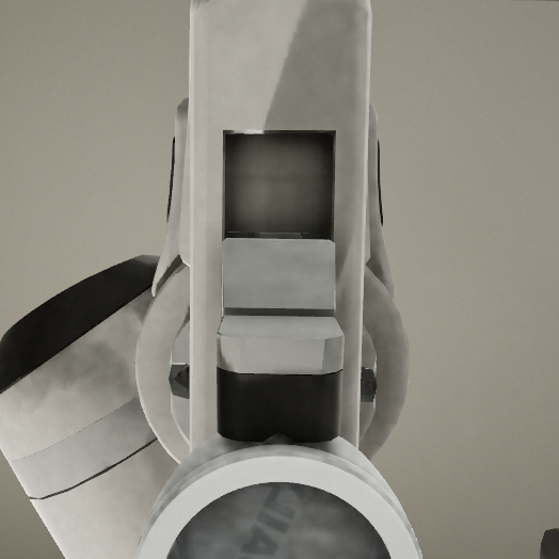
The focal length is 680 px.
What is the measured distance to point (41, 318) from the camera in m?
0.281

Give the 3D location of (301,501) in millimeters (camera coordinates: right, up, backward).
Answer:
(4, -36, -110)

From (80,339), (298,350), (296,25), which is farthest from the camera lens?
(80,339)

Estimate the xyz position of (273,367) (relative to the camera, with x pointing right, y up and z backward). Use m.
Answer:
(-0.001, -0.012, -0.091)

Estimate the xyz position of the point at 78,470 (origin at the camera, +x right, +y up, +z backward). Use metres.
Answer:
(-0.081, -0.077, -0.271)

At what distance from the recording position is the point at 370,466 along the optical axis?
0.322ft

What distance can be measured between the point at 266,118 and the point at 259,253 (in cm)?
3.0

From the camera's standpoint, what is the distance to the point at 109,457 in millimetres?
271

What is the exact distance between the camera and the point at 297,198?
142mm

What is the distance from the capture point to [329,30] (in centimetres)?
13.1

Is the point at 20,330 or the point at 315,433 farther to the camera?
the point at 20,330

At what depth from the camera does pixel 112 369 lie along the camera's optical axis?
0.273 metres

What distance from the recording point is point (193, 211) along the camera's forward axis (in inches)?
5.42

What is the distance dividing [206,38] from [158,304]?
0.101m

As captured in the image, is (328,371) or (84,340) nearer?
(328,371)

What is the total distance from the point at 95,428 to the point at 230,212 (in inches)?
6.28

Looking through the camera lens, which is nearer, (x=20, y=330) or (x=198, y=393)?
(x=198, y=393)

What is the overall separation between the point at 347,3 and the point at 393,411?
0.430 ft

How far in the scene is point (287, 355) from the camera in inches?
3.59

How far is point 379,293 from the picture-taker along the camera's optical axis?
0.214 meters

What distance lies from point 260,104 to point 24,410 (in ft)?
0.622

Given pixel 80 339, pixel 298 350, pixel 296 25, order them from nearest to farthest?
pixel 298 350 → pixel 296 25 → pixel 80 339
